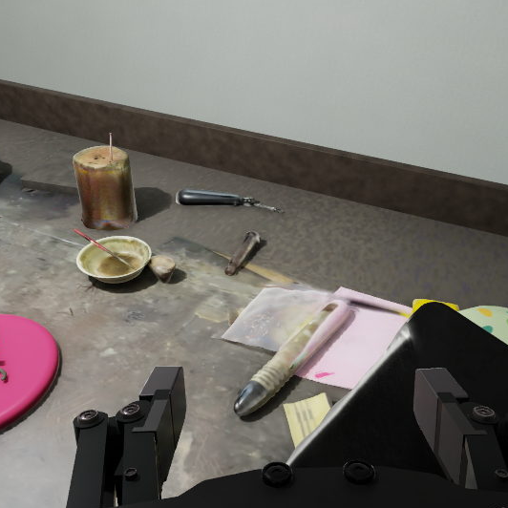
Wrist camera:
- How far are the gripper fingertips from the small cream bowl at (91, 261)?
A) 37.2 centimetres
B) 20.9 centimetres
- A)
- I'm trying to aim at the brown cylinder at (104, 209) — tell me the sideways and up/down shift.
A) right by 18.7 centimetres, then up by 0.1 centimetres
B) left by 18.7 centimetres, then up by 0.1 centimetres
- B)
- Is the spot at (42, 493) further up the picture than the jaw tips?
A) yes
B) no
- B)
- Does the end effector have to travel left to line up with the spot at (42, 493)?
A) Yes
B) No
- A)
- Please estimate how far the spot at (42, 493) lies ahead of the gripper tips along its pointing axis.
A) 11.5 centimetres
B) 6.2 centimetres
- A)
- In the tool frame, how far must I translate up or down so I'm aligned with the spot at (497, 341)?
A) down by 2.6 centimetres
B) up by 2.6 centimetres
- A)
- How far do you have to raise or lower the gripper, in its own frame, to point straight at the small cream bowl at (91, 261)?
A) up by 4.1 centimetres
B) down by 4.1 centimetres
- B)
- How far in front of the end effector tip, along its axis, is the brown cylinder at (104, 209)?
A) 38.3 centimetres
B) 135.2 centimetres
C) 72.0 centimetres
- A)
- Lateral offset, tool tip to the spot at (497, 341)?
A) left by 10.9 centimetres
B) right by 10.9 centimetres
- B)
